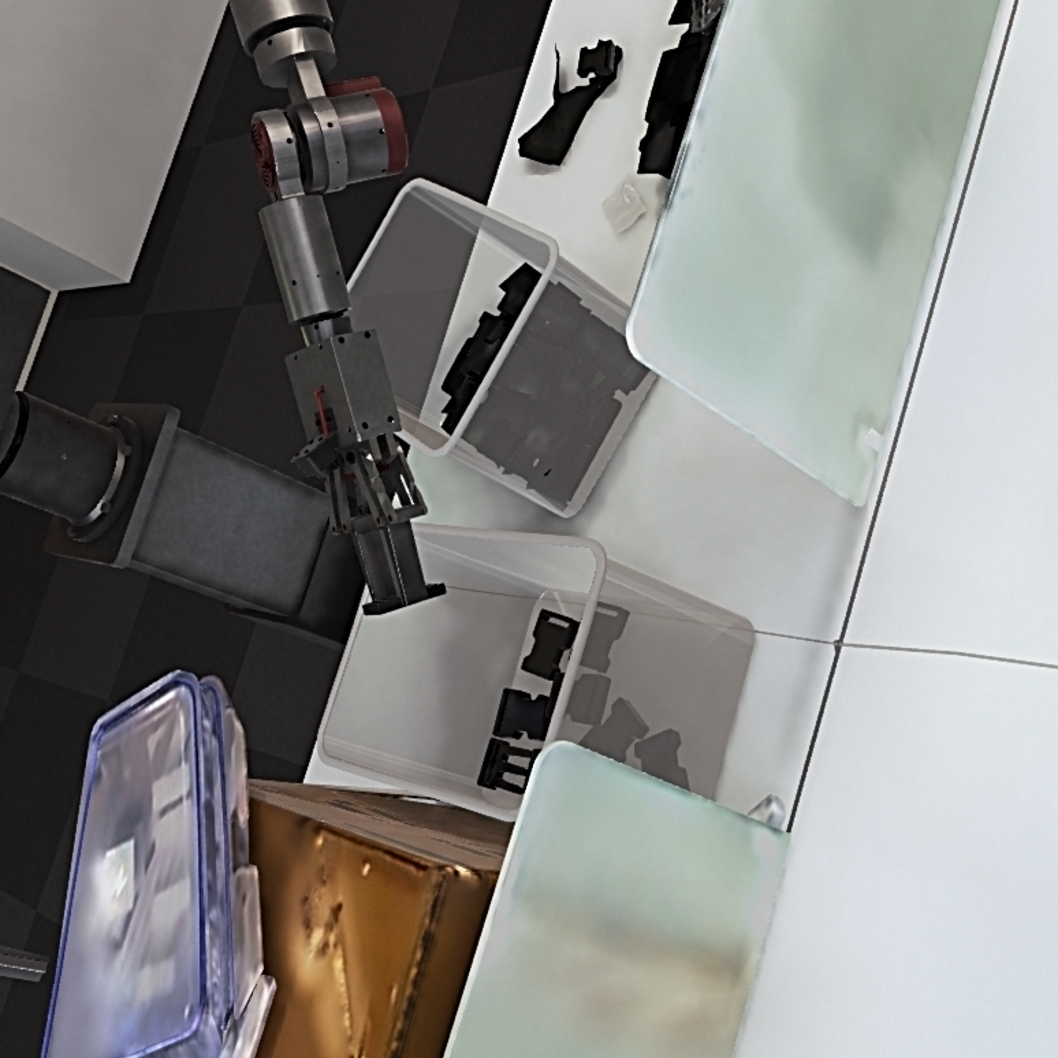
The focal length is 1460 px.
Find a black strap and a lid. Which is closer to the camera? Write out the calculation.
Black strap: pixel (558, 129), depth ≈ 156.3 cm
Lid: pixel (134, 808), depth ≈ 108.7 cm
Comparison: 108.7 < 156.3
Closer: lid
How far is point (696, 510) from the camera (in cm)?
127.9
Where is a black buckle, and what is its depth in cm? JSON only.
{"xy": [543, 649], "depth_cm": 133.7}
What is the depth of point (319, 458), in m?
1.117
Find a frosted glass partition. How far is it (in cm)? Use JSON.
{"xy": [853, 205], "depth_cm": 110.4}
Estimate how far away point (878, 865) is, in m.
1.051
